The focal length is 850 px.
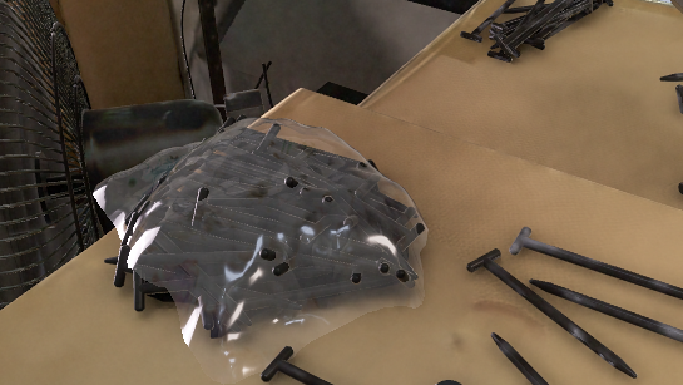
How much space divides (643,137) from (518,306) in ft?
0.744

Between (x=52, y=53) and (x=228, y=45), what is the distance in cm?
92.1

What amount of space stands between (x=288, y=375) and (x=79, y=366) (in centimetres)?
8.9

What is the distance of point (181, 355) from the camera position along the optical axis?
0.362 metres

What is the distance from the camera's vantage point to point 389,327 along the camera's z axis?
14.64 inches

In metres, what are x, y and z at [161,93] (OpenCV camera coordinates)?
(-0.333, -0.183, 1.566)

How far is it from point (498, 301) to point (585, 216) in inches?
3.08

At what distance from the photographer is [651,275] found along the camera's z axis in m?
0.394

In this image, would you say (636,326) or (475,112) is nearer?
(636,326)

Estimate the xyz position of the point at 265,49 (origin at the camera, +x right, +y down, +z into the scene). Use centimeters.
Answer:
(-14.6, -27.3, 162.3)

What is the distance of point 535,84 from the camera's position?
0.610m

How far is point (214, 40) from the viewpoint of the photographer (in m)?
1.217

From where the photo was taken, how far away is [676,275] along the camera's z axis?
1.290 ft

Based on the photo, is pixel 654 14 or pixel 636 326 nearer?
pixel 636 326

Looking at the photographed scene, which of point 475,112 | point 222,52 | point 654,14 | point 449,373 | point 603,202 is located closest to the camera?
point 449,373

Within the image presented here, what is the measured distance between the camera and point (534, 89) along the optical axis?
60.6 centimetres

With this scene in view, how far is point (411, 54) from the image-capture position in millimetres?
1429

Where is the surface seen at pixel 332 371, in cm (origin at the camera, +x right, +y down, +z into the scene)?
(-0.4, 7.4, 35.3)

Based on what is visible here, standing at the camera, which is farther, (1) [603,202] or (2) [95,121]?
(2) [95,121]

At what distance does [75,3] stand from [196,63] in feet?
1.264

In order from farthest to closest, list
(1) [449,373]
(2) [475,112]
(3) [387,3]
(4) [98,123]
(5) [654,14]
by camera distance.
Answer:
(3) [387,3] > (4) [98,123] > (5) [654,14] > (2) [475,112] > (1) [449,373]

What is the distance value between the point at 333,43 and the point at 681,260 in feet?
3.821

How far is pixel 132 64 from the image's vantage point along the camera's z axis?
150.3 centimetres
